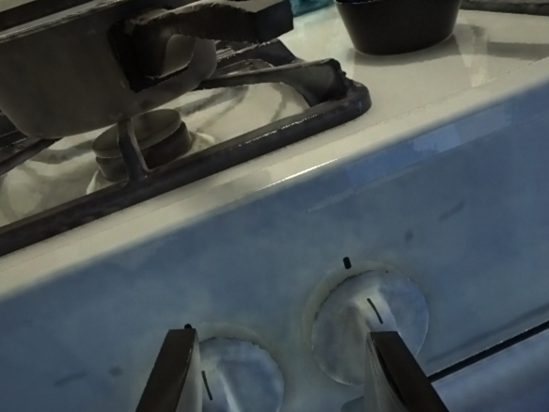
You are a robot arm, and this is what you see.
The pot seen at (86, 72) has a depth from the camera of 0.218 metres.
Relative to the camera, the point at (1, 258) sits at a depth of 0.200 metres.
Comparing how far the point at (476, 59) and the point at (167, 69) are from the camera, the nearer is the point at (167, 69).
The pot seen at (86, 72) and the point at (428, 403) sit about 0.215 metres from each other.
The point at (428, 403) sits 0.072 metres from the camera.
